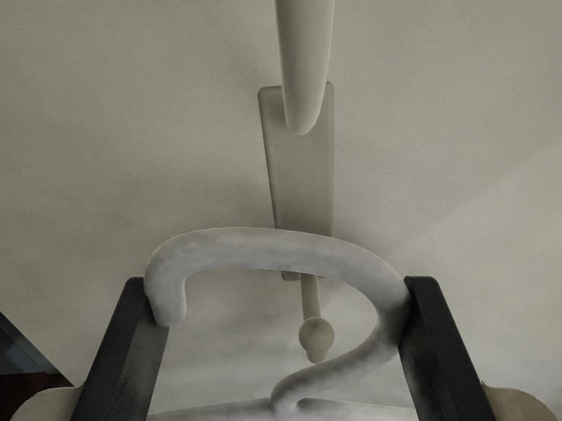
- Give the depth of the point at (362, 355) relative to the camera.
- 10.4cm, roughly.
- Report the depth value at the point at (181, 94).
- It's roughly 8.3cm from the lens.
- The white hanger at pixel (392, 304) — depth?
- Its depth is about 8.5cm.
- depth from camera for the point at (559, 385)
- That's 18.2cm.
